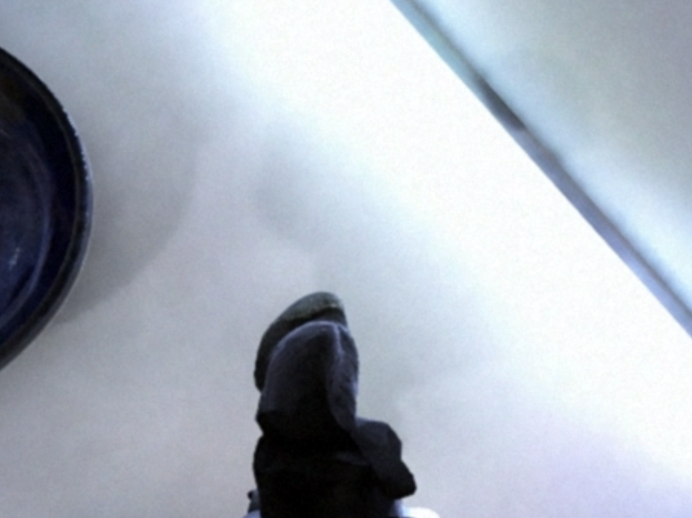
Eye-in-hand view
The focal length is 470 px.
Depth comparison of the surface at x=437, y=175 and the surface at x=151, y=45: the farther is the surface at x=437, y=175.
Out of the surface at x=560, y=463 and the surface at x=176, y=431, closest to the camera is the surface at x=176, y=431.
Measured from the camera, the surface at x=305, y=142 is 33.4 cm away.
